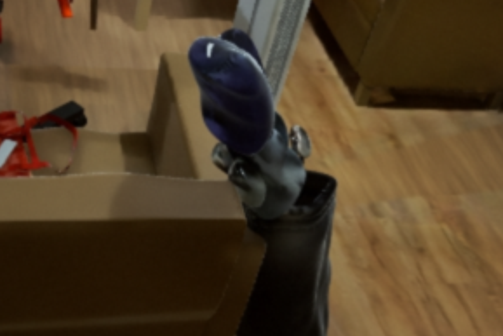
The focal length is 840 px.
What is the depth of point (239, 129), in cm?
145.3
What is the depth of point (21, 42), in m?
3.221
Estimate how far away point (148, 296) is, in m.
1.573
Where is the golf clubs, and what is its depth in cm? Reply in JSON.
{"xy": [237, 75], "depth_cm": 136.5}
